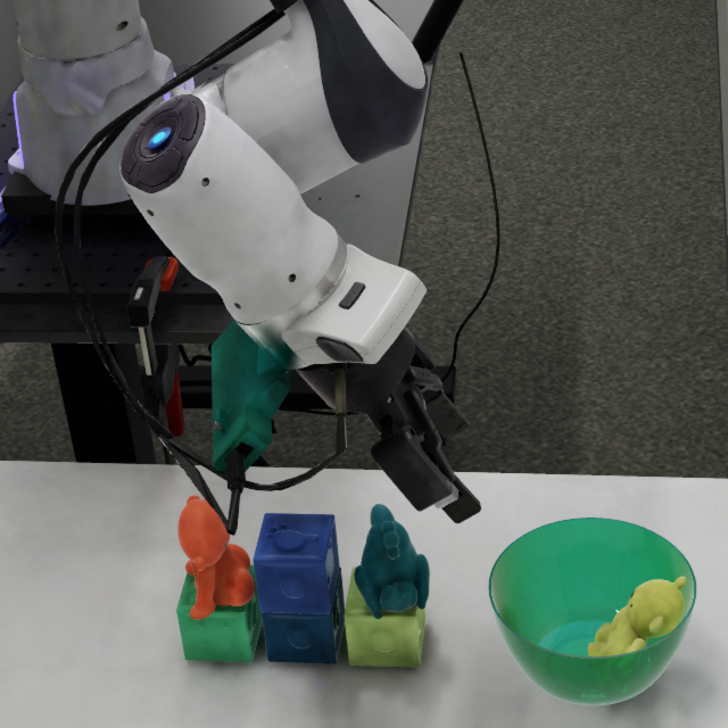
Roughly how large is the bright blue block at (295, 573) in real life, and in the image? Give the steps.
Actual span ≈ 7.4 cm
Opposite edges: (294, 612), (297, 514)
Span in the image = √((297 - 294)² + (612 - 514)²) = 98 px
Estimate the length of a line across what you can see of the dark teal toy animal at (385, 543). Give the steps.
Actual span ≈ 8.2 cm
Opposite edges: (377, 503), (400, 611)
Span in the image = √((400 - 377)² + (611 - 503)²) = 110 px
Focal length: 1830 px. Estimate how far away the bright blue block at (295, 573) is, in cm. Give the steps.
Distance = focal length × actual span / span in the image = 1830 × 7.4 / 98 = 138.2 cm
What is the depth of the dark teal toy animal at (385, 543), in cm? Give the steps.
Distance = focal length × actual span / span in the image = 1830 × 8.2 / 110 = 136.4 cm
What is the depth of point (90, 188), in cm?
167.4
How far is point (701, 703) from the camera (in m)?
1.34
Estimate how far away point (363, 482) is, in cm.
157.6
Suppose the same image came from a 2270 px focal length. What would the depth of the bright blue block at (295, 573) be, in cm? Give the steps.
Distance = focal length × actual span / span in the image = 2270 × 7.4 / 98 = 171.4 cm
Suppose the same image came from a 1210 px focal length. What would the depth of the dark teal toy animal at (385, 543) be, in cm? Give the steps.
Distance = focal length × actual span / span in the image = 1210 × 8.2 / 110 = 90.2 cm
